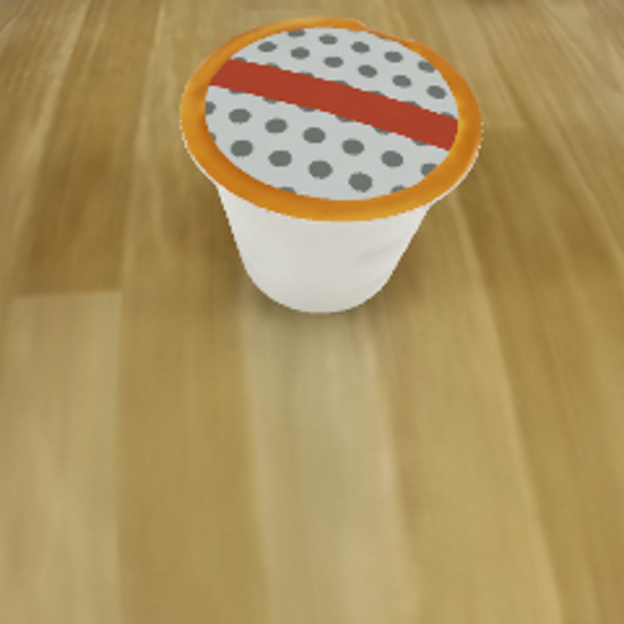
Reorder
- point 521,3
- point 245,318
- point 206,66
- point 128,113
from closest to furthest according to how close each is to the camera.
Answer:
point 206,66 < point 245,318 < point 128,113 < point 521,3

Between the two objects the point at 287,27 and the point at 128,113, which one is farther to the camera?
the point at 128,113

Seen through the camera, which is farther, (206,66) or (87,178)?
(87,178)

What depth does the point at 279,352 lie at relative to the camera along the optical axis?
120 mm

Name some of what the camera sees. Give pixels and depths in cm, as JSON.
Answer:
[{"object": "coffee pod", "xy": [300, 115], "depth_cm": 9.0}]

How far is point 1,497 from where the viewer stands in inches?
4.04

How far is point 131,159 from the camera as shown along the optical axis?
0.468 feet

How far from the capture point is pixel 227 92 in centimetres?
9.3

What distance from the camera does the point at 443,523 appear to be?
4.11 inches

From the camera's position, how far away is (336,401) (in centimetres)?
11.5

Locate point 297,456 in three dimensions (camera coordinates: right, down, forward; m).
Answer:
(-0.003, 0.027, 0.110)

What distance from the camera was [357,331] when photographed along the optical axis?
0.403 feet

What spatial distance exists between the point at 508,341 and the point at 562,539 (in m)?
0.044

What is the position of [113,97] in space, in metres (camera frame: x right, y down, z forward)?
(-0.058, -0.060, 0.154)

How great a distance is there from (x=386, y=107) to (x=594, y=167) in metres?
0.089

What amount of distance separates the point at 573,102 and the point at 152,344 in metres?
0.141

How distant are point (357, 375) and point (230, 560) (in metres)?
0.044

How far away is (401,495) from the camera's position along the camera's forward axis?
0.351ft
